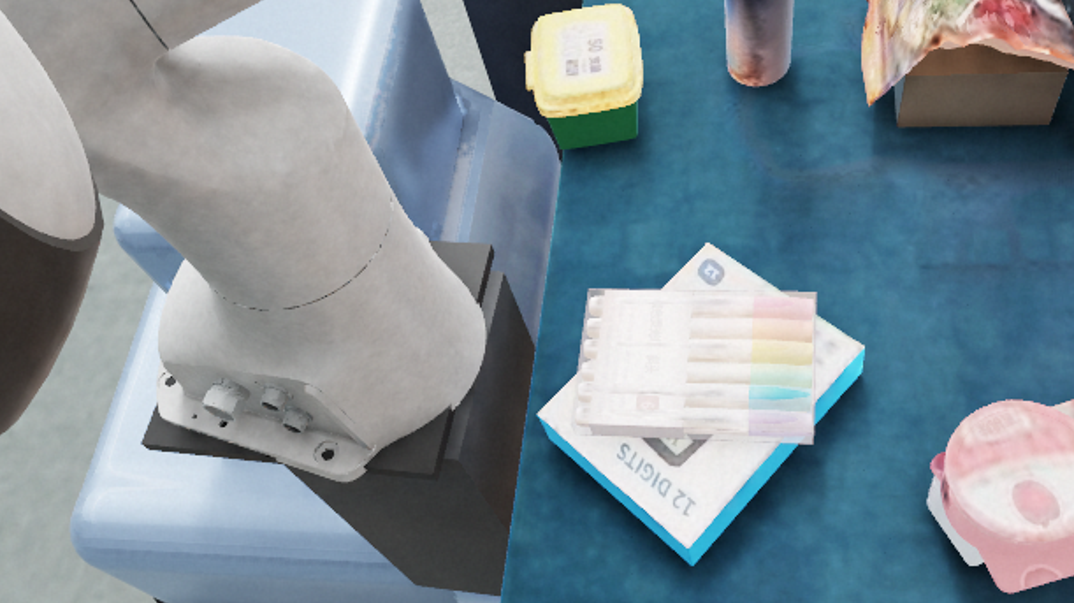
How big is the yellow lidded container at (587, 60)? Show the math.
Physical size ≈ 9.5 cm
Opposite edges: (575, 9), (594, 145)
Size in pixels = √((594 - 575)² + (145 - 9)²) = 137 px
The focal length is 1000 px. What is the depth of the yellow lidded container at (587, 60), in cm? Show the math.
Depth = focal length × physical size / size in pixels = 1000 × 9.5 / 137 = 69.3 cm
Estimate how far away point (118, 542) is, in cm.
103.8
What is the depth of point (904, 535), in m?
0.56
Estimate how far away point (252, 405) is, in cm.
63.1
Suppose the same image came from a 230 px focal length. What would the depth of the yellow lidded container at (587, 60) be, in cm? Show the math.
Depth = focal length × physical size / size in pixels = 230 × 9.5 / 137 = 15.9 cm
